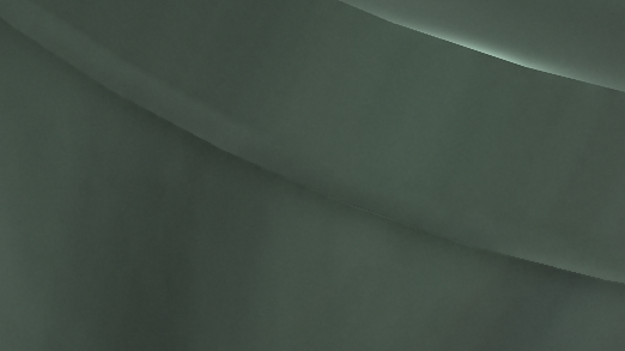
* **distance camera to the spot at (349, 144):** 21.3 centimetres
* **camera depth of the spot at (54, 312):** 24.1 centimetres
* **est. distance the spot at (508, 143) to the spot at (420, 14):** 1.1 centimetres
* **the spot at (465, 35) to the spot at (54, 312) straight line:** 5.3 centimetres
